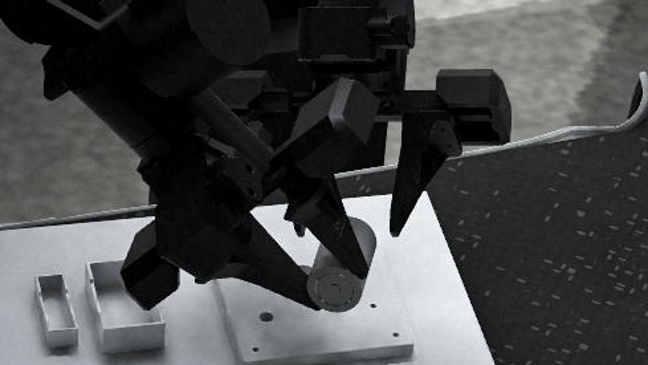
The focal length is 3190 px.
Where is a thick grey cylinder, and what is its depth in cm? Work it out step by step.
Position in the image: (339, 286)
Endpoints: (311, 268), (357, 303)
Size in pixels = √((357 − 311)² + (303 − 268)²) = 58 px
Physical size ≈ 3.5 cm
Depth = focal length × physical size / size in pixels = 3190 × 3.5 / 58 = 192.5 cm
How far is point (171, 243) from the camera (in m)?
1.816
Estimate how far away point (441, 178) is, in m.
2.161
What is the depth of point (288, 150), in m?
1.860
